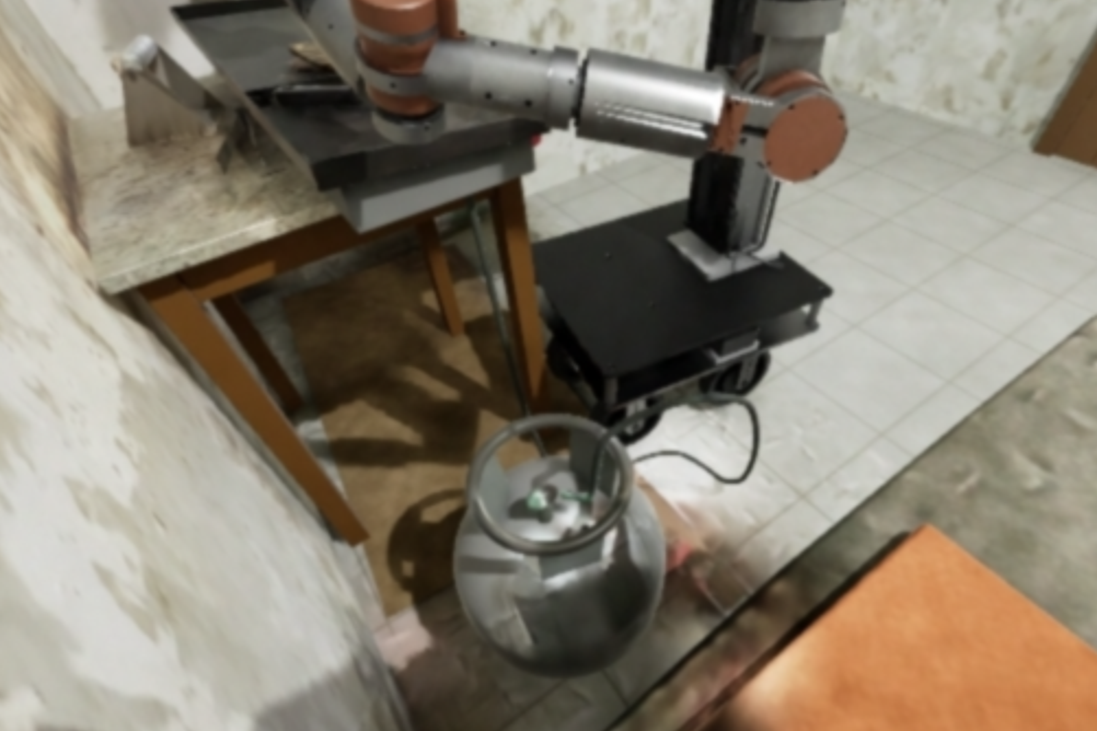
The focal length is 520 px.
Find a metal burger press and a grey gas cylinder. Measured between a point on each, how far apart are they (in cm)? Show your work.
Metal burger press: at (165, 93), depth ≈ 77.8 cm
Grey gas cylinder: at (605, 570), depth ≈ 76.2 cm
Gap in the image plane ≈ 96.1 cm
Depth gap = 77.8 − 76.2 = 1.6 cm
Distance = √(gap in the image plane² + depth gap²) = √(96.1² + 1.6²) = 96.1 cm
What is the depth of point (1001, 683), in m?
0.244
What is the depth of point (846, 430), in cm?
131.1
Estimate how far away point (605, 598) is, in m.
0.754
